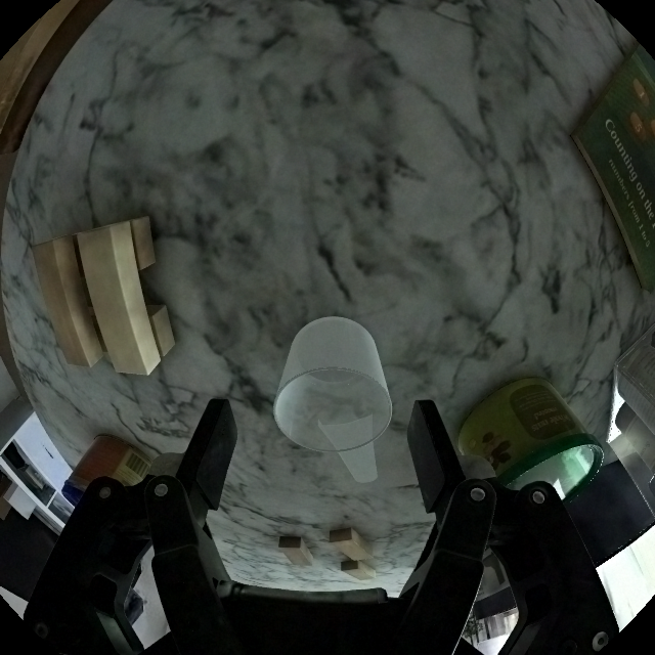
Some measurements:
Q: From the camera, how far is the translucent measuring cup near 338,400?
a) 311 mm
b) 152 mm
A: b
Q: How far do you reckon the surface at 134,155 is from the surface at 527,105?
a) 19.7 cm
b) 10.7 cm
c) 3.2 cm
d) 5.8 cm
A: a
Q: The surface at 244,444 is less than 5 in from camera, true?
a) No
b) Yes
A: a
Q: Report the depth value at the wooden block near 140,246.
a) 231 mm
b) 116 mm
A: b
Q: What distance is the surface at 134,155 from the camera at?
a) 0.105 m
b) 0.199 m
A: a
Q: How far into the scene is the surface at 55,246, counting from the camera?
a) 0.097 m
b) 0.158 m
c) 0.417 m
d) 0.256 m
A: a
